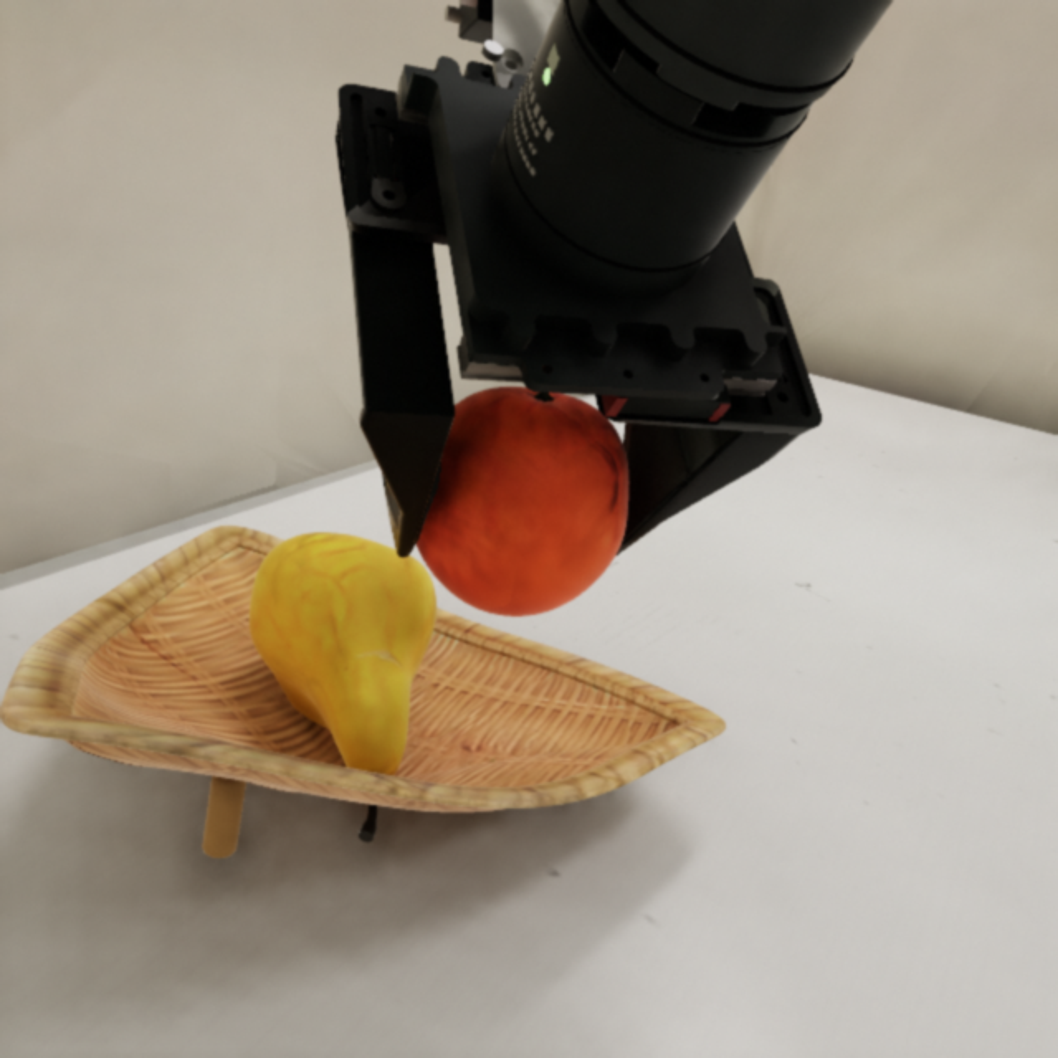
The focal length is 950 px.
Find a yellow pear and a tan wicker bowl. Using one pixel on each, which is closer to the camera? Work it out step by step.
Yellow pear: at (343, 638), depth ≈ 31.1 cm
Tan wicker bowl: at (495, 705), depth ≈ 36.6 cm
Depths: 31.1 < 36.6
Closer to the camera: yellow pear
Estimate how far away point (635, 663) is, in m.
0.439
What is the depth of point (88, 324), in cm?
44.9
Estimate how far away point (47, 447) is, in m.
0.451
